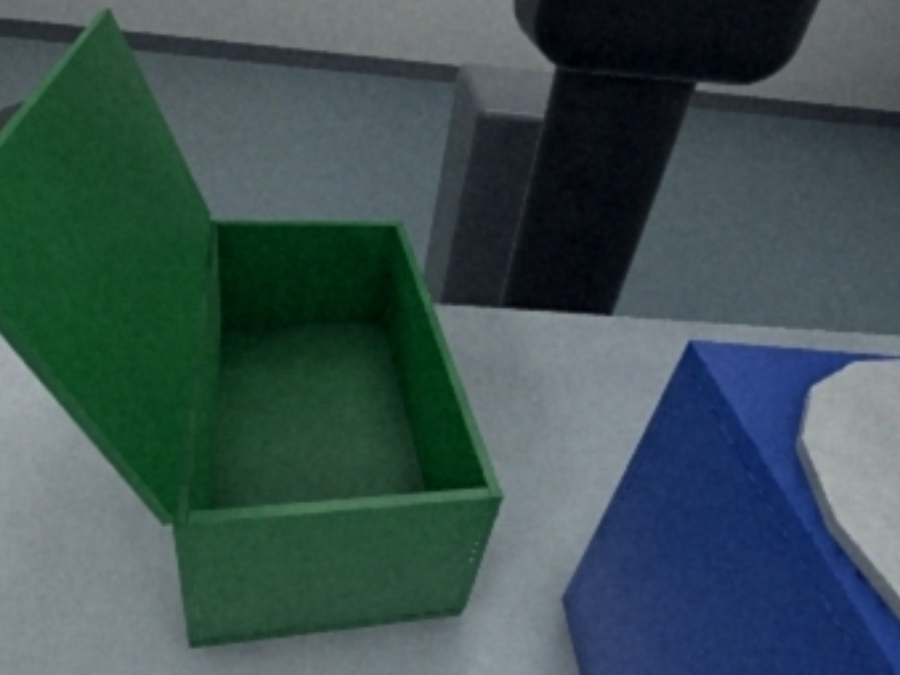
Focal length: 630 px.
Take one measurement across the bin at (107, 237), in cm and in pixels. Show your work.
Real size ≈ 21.2 cm
Edge pixels: (53, 69), (419, 620)
Size in the image = √((419 - 53)² + (620 - 69)²) = 661 px
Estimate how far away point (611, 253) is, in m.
0.61
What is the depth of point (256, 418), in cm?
28.7
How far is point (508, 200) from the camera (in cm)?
78.5
